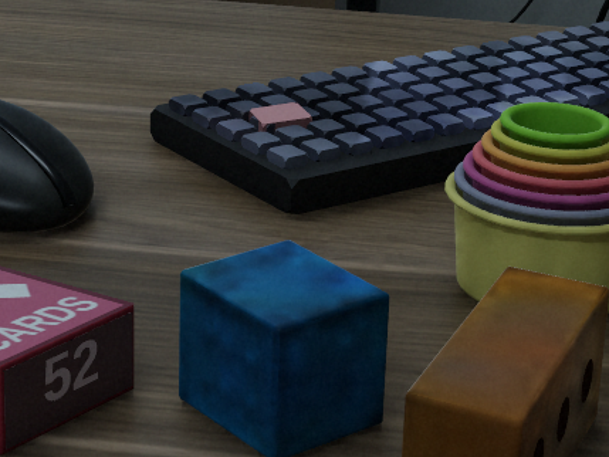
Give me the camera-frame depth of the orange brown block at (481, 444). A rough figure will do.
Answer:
0.60 m
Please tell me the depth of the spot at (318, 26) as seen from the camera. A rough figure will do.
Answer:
1.13 m
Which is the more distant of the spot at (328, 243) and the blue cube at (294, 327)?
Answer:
the spot at (328, 243)
